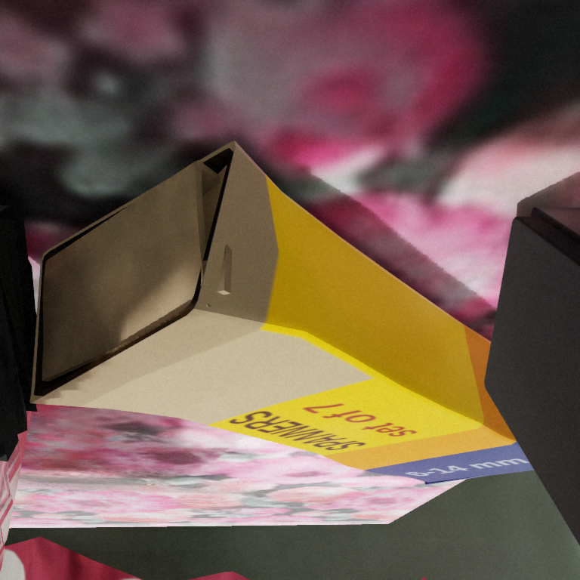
Q: Measure the point at [16, 377] to the cardboard box located at [354, 384], straight line. Measure in inches. Number only.
A: 1.7
Q: Depth of the cardboard box located at [354, 384] from the viewer, in inches? Number only.
A: 3.2
Q: I want to know how far the point at [435, 396] is from the point at [526, 373]. Measure in inches. Number only.
A: 0.7
Q: Depth to the point at [177, 248], please. Measure in inches. Number only.
A: 2.5
Q: 1.7 inches — is the point at [439, 394] closer than that to the camera?
A: Nope
